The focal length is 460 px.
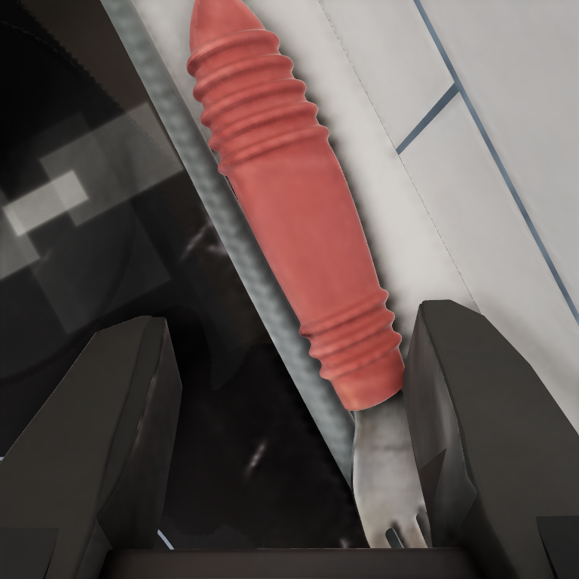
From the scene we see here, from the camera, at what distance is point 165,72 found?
9.7 centimetres

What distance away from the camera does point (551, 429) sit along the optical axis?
0.061m

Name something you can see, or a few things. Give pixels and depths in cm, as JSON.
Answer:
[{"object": "fork", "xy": [243, 82], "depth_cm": 8.8}]

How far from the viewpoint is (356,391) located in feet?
0.302

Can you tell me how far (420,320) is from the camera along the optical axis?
3.22 inches

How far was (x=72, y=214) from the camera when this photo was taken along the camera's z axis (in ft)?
0.318

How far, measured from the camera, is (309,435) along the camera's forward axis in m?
0.099

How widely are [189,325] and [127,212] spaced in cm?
2.7

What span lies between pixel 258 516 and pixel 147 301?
52mm

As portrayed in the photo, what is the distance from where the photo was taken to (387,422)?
0.317 ft

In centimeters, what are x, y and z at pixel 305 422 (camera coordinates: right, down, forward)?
(0.3, 2.9, 9.9)

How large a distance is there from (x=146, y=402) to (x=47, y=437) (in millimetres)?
14

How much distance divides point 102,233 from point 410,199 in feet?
0.220

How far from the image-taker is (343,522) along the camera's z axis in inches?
3.94

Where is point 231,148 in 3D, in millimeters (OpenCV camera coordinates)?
(-11, -27, 89)
